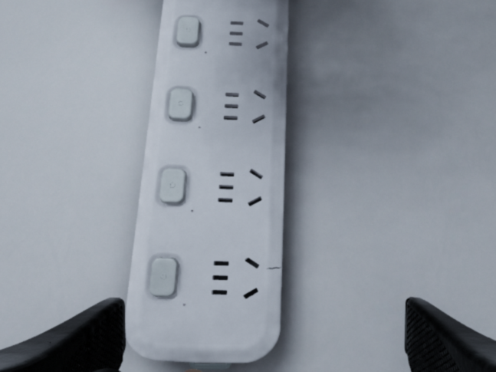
Question: If we only count the gripper's forward direction, how far is the point at (389,116) from the fingertips, in millimetres? Just the number.
Answer: 109

Question: would 170 millimeters of forward travel leave the gripper short of the point at (402,272)
Yes or no?
Answer: no

Question: Do you need to move left to be aligned with the point at (402,272)? Yes or no?
Answer: no

Question: For the point at (389,116), give the up-or-down offset from the gripper's boresight in the wrist image. [millimetres] Just the number. Positive means up.
Answer: +69

Question: Sideways adjustment for the point at (389,116), in millimetres? Just the number. Use signs: + is right.
Answer: +70

